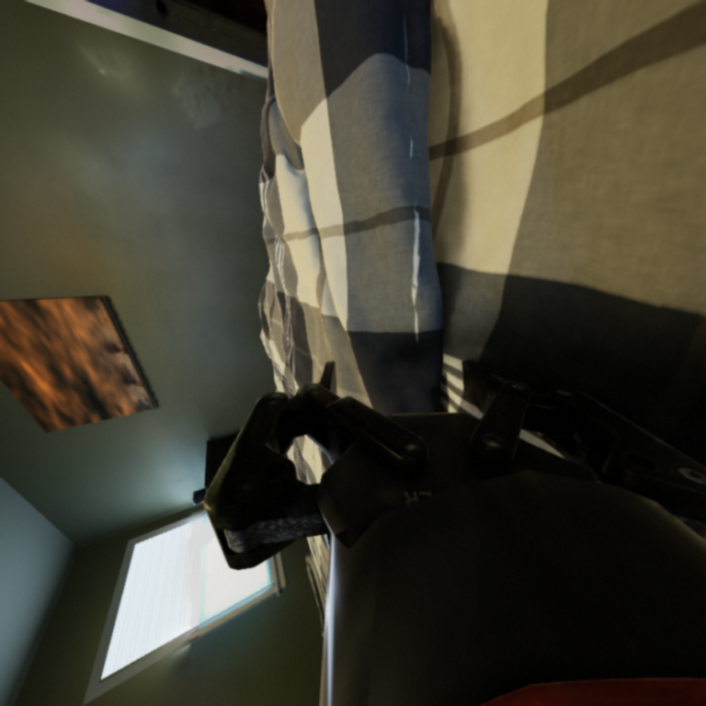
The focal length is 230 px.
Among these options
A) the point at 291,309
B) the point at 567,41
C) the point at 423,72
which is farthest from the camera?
the point at 291,309

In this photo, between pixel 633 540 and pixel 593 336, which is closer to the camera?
pixel 633 540

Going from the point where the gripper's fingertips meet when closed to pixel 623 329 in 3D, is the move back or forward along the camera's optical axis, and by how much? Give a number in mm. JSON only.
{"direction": "back", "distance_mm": 73}

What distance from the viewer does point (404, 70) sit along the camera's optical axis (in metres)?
0.130

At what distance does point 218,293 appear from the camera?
5.517 feet

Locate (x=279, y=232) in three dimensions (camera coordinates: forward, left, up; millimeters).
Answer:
(292, 94, 155)

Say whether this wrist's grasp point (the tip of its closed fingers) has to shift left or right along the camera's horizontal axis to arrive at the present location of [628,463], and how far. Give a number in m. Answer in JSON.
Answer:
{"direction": "right", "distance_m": 0.049}

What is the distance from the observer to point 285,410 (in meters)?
0.104

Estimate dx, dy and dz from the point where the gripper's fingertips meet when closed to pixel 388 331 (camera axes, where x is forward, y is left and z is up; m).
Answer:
(0.006, 0.004, 0.026)

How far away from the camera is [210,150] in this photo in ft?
4.407

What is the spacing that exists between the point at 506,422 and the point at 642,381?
0.069 metres

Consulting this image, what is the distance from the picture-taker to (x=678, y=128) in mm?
69

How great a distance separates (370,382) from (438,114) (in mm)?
195

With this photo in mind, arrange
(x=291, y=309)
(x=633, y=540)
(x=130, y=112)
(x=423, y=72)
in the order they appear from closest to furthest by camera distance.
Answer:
(x=633, y=540) → (x=423, y=72) → (x=291, y=309) → (x=130, y=112)

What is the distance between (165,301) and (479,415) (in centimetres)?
200.6

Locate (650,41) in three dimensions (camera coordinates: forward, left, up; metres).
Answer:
(0.070, -0.092, 0.096)

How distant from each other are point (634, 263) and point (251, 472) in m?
0.156

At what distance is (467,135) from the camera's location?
0.149m

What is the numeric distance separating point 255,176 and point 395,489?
6.447ft

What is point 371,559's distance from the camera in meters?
0.038

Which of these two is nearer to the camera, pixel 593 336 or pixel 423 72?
pixel 593 336

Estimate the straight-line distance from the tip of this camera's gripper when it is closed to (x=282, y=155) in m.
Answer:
0.249

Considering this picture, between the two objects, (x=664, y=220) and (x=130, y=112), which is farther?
(x=130, y=112)

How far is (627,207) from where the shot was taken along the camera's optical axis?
0.086m

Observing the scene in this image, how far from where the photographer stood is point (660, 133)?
0.073 m

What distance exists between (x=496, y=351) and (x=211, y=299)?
6.396ft

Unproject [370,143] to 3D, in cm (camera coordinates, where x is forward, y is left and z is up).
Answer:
(13.8, -1.1, 12.7)
